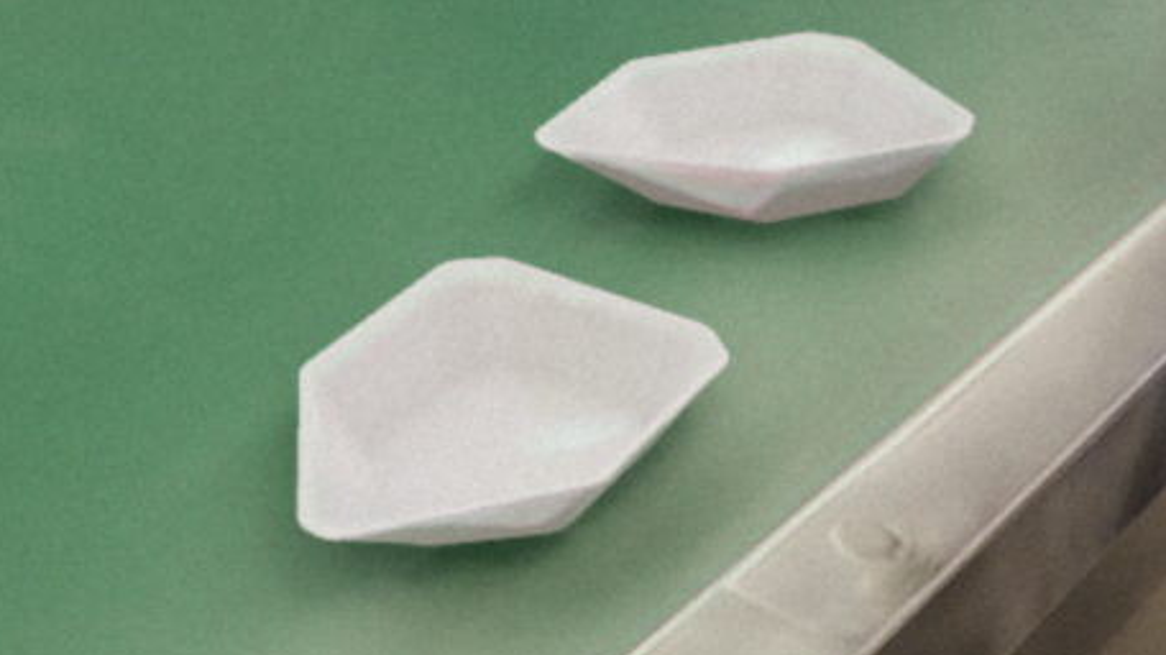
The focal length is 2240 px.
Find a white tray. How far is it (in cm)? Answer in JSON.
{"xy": [589, 377], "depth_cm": 58.3}
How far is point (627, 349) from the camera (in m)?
0.58
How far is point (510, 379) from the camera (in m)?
0.59
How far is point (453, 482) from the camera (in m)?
0.55
